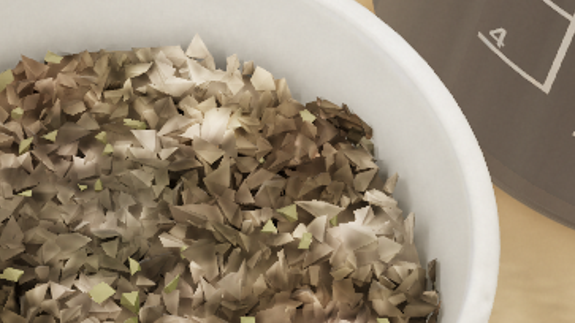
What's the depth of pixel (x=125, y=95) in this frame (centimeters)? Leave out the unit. 32.6
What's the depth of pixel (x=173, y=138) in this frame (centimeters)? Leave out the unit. 32.6
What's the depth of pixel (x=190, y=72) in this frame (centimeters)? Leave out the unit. 32.8
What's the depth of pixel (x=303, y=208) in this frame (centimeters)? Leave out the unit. 31.9
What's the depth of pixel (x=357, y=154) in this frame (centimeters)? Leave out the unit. 32.6
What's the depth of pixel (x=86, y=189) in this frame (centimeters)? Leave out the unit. 32.1
